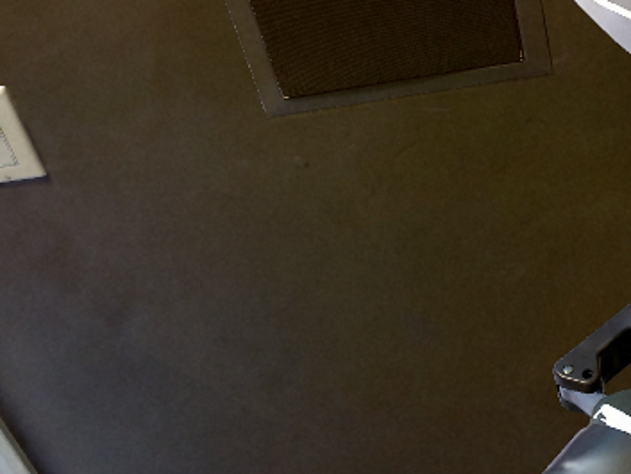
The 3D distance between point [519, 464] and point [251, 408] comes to 33 centimeters.
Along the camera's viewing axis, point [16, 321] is 168 centimeters out.
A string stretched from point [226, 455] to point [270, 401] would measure 12 centimeters.
